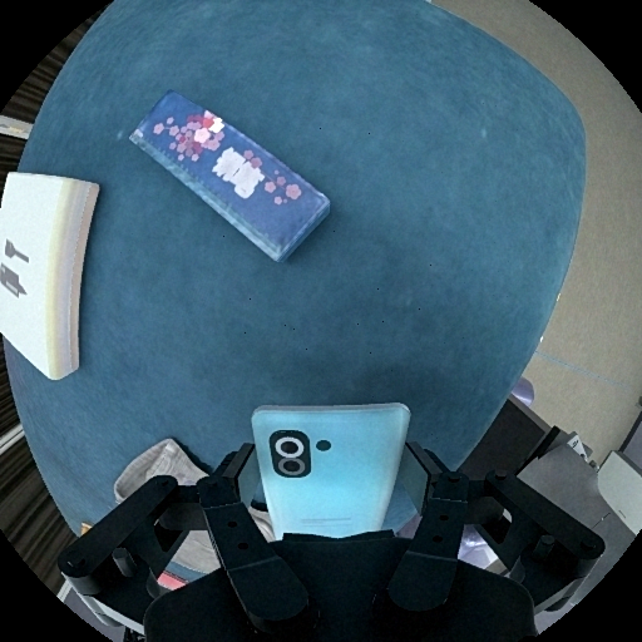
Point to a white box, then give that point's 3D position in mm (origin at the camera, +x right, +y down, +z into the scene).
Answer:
(35, 260), at (-264, -56, 135)

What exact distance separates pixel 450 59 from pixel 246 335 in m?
0.321

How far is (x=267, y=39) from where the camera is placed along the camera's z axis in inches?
5.29

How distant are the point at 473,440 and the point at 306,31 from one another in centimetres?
44.1

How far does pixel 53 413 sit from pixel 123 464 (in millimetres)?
152

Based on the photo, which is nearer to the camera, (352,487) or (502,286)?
(352,487)

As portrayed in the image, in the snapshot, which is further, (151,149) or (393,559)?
(151,149)

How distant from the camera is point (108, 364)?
0.210 metres

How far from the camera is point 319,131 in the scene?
0.534 ft

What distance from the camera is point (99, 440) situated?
24.0cm

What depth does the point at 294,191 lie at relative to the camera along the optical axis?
0.466 ft

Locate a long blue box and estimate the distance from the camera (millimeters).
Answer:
[171, 139], 130 millimeters

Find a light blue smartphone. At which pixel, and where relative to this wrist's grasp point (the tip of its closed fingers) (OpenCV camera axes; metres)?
[335,483], offset (0.002, 0.012, -0.004)

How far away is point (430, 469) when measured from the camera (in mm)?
87

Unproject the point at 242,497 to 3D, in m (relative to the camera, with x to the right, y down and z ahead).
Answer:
(-0.031, 0.071, 0.086)

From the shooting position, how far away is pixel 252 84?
5.88 inches

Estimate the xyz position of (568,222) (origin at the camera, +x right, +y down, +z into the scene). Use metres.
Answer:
(0.259, -0.103, 0.174)

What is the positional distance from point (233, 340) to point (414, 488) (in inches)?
6.53

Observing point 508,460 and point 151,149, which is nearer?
point 151,149

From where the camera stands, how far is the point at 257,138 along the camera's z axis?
0.536ft
